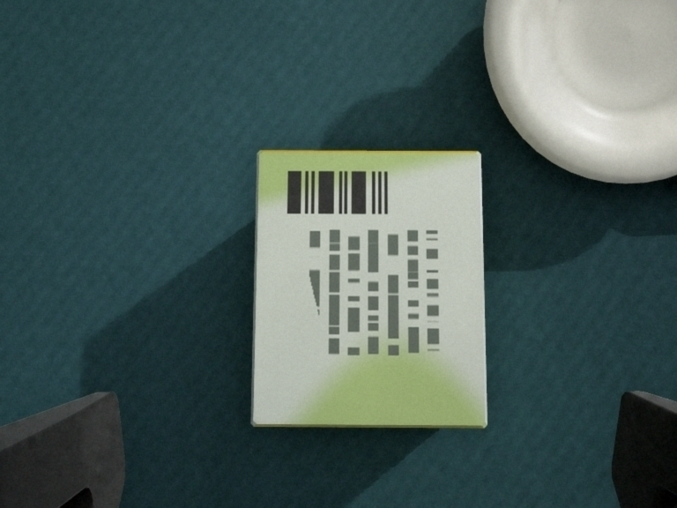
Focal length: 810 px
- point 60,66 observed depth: 200 mm.
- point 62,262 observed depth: 195 mm.
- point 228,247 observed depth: 196 mm.
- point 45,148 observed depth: 198 mm.
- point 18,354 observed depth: 191 mm.
